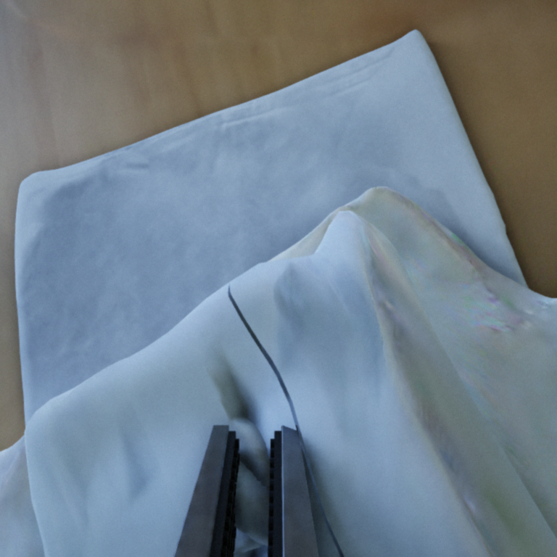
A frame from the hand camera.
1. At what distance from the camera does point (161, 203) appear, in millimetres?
387 millimeters
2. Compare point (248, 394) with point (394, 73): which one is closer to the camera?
point (248, 394)
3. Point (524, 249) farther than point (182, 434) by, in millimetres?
176 millimeters
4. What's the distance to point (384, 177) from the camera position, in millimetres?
351 millimeters
